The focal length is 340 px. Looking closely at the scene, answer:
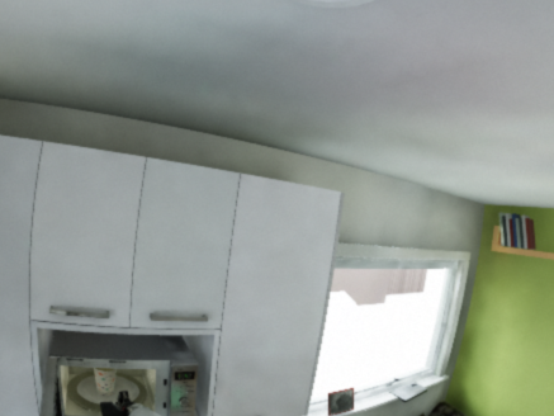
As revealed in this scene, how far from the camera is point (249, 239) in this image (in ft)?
3.483

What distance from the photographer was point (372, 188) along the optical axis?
5.945 feet

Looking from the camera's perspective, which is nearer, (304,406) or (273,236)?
(273,236)

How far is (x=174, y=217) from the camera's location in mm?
945

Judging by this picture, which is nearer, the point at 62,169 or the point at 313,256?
the point at 62,169

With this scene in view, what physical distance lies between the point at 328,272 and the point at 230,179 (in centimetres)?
49.9

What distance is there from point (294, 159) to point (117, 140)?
783mm

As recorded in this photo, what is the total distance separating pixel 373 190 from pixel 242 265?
40.32 inches

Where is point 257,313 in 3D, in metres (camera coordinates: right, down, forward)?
(-0.062, 0.347, 1.092)

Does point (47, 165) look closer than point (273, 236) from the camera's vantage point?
Yes

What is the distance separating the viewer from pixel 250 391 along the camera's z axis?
1.095 meters

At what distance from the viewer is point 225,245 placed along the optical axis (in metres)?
1.024

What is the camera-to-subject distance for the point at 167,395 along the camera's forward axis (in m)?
0.993

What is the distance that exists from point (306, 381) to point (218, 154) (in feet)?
3.188

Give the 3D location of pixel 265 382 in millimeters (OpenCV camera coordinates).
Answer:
(-39, 622, 1122)

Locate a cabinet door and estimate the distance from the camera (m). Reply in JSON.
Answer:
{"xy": [268, 261], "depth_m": 1.099}

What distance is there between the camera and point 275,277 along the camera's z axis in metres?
1.116

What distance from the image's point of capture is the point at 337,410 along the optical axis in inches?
69.87
